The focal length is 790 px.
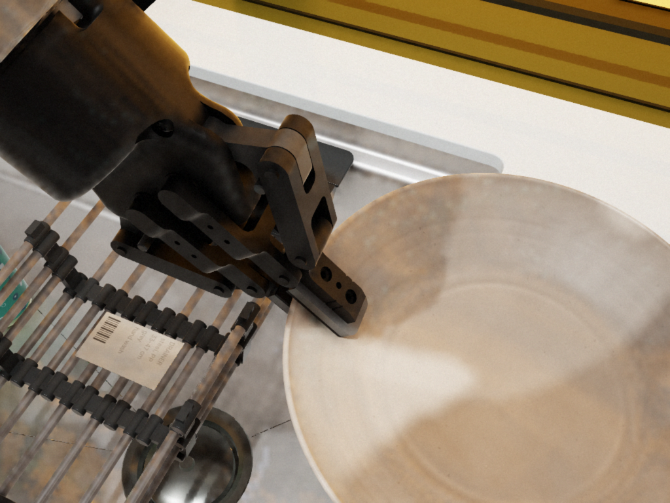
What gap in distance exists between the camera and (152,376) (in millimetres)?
587

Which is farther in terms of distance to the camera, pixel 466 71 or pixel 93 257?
pixel 93 257

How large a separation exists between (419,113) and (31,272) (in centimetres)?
46.0

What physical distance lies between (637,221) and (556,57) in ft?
0.979

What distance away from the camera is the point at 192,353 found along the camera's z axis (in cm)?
75.9

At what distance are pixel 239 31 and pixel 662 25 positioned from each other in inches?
13.87

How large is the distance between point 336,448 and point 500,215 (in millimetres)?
145

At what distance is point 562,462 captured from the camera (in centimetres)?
33.3

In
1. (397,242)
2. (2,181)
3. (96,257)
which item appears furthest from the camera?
(2,181)

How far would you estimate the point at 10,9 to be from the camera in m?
0.241

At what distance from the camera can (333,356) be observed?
0.342 metres

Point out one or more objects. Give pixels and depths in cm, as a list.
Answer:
- dish rack (115, 339): 60.8 cm

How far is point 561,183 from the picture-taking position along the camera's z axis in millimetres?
554

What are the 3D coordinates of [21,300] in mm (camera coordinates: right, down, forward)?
(-237, 37, 596)

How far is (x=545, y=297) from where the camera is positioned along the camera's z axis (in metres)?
0.379

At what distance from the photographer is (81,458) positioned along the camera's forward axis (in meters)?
0.701

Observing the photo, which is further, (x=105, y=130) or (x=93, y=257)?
(x=93, y=257)

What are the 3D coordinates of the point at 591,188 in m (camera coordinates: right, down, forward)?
(0.179, -0.044, 0.551)
